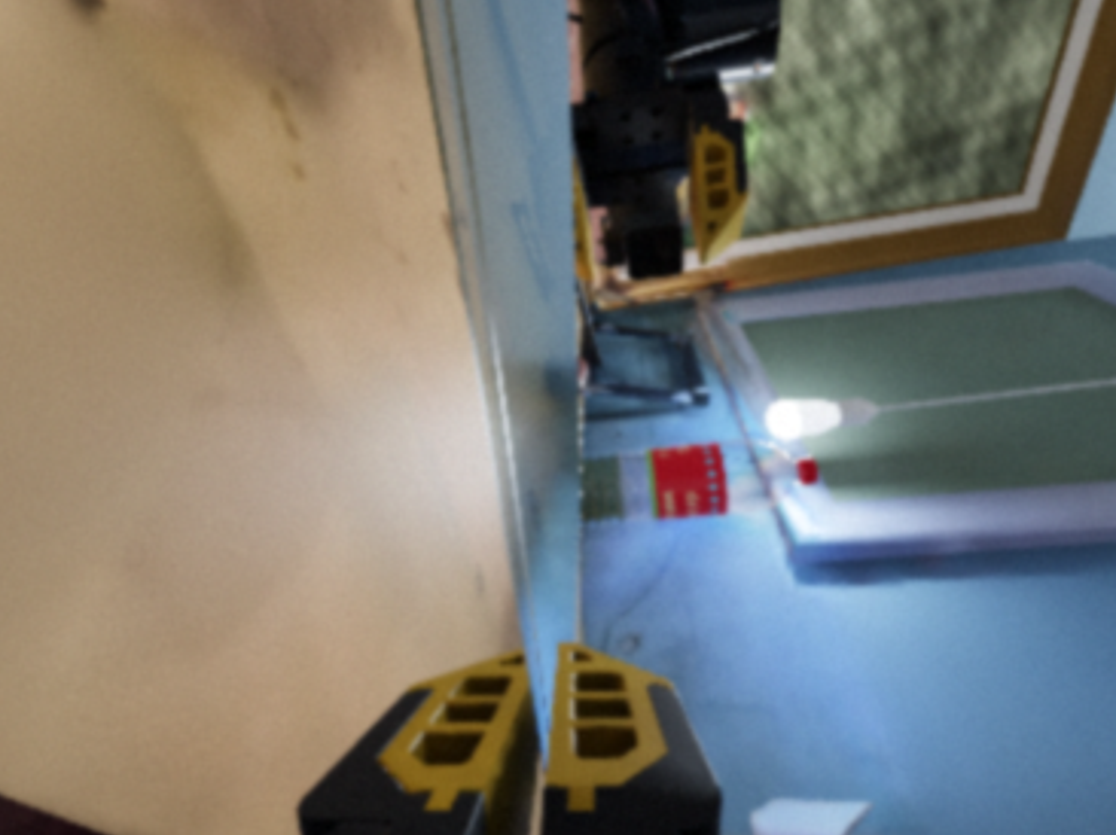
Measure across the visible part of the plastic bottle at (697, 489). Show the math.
Actual span ≈ 7.7 cm
Endpoints: (693, 445), (700, 517)
Span in pixels = √((700 − 693)² + (517 − 445)²) = 72 px
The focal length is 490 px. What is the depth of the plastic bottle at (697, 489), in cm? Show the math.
Depth = focal length × actual span / span in pixels = 490 × 7.7 / 72 = 52.4 cm
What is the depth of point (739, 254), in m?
1.175
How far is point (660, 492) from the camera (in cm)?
51.3
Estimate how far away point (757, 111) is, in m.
1.023
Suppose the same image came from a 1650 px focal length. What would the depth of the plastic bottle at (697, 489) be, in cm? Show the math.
Depth = focal length × actual span / span in pixels = 1650 × 7.7 / 72 = 176.5 cm
